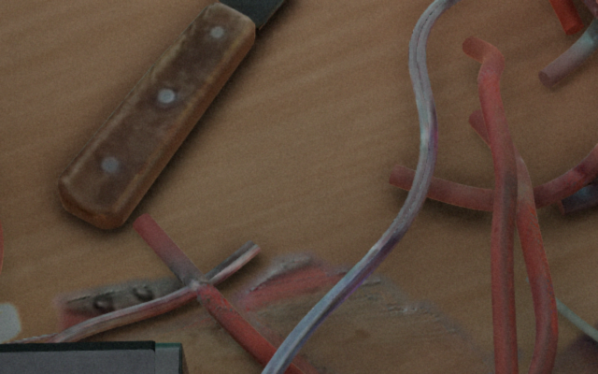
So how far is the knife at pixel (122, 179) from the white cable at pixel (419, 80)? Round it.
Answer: 4 inches
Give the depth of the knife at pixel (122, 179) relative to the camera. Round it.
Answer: 30 inches
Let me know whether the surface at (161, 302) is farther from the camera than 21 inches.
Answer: Yes
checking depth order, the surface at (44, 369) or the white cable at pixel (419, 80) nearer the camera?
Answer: The surface at (44, 369)
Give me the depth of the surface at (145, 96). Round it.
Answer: 30 inches
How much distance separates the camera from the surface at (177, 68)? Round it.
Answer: 30 inches
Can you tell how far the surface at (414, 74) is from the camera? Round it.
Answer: 29 inches
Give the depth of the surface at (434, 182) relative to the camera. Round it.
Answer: 29 inches
